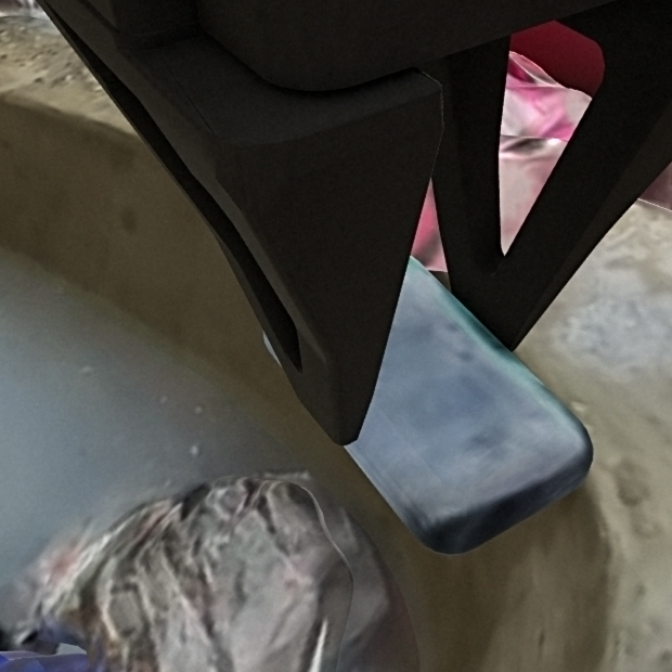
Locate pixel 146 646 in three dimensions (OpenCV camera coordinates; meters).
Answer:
(-0.056, 0.092, 0.258)

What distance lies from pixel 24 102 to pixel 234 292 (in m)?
0.14

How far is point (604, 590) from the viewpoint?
0.650 feet

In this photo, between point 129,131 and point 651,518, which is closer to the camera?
point 651,518

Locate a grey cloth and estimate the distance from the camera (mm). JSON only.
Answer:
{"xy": [234, 628], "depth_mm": 254}

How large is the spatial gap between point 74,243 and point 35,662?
8.01 inches

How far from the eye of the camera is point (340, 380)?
0.12 m

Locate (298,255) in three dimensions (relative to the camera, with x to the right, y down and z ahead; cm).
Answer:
(-0.3, -0.7, 8.4)

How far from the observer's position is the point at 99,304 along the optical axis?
1.268 feet

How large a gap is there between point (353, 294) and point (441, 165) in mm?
62

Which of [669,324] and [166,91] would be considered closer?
[166,91]

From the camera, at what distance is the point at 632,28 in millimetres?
107

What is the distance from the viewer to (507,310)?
0.491ft

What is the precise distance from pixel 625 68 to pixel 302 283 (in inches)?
2.03

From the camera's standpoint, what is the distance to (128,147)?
14.65 inches

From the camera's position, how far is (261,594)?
10.42 inches

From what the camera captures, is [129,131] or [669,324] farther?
[129,131]

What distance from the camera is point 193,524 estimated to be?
0.933 ft
